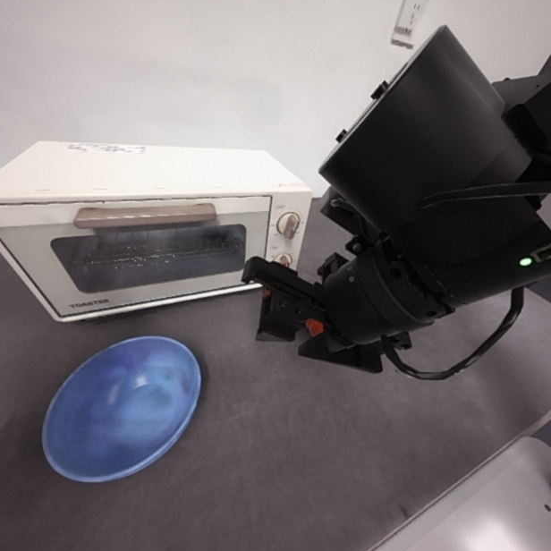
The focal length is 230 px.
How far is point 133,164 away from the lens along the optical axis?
0.31 m

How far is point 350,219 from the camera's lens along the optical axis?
187mm

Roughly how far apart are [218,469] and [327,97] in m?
0.85

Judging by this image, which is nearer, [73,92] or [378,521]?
[378,521]

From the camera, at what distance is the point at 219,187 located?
289 mm

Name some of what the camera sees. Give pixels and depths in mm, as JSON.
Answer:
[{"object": "blue bowl", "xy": [136, 427], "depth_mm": 259}, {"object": "cream toaster oven", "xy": [160, 204], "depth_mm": 266}]

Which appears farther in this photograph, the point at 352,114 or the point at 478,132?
the point at 352,114

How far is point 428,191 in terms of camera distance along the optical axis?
0.08 meters

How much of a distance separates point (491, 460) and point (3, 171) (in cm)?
64.7

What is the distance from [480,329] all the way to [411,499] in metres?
0.35

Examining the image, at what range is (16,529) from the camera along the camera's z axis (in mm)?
197

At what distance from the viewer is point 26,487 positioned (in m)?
0.22

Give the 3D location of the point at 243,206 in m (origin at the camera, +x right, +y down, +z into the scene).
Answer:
(-0.042, -0.092, 0.304)

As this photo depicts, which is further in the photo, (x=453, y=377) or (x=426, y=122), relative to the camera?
(x=453, y=377)

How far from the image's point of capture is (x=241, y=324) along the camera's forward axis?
383mm

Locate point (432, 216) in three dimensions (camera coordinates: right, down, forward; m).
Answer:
(0.062, -0.023, 0.089)

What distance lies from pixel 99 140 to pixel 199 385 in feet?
2.06

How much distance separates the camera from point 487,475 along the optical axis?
259 millimetres
